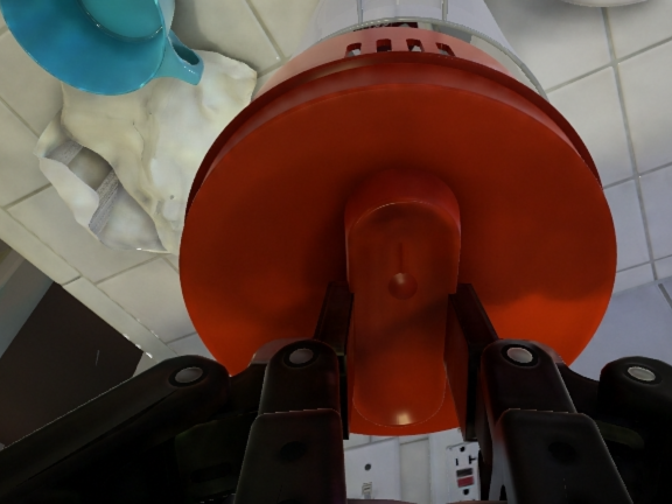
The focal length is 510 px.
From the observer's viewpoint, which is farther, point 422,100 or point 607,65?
point 607,65

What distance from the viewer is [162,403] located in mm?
80

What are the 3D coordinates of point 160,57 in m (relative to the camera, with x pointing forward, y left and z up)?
(0.331, 0.110, 0.123)

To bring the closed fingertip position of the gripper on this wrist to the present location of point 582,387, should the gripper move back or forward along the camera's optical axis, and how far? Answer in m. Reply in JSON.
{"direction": "back", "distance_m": 0.049}

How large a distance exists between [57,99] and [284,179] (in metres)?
0.39

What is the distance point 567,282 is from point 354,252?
6.1 centimetres

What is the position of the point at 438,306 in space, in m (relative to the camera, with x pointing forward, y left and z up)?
(0.124, -0.025, -0.013)

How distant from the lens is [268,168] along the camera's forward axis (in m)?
0.12

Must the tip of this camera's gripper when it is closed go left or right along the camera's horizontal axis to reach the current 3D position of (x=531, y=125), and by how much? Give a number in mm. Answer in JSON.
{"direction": "right", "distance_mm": 26}

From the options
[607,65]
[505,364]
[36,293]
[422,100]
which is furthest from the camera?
[36,293]

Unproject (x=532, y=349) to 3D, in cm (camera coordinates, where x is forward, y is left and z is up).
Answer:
(8.8, -3.5, -1.7)

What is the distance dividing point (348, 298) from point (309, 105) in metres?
0.04

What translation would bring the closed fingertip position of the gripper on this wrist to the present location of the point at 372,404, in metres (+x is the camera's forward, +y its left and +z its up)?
(0.010, 0.006, -0.026)

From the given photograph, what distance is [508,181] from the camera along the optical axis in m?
0.12

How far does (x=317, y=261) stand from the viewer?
134 millimetres

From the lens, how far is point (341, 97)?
0.11 meters

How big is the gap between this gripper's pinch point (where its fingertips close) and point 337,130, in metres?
0.05

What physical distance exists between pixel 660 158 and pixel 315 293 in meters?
0.41

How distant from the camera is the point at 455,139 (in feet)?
0.37

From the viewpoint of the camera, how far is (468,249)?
129 mm

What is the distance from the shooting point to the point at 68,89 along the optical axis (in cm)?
39.4

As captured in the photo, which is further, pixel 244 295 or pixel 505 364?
pixel 244 295

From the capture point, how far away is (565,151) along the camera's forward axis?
11.2cm

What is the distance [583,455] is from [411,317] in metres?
0.07

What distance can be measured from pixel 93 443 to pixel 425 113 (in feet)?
0.28

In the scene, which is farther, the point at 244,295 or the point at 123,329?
the point at 123,329

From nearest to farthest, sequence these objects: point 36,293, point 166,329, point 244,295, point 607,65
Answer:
point 244,295
point 607,65
point 166,329
point 36,293
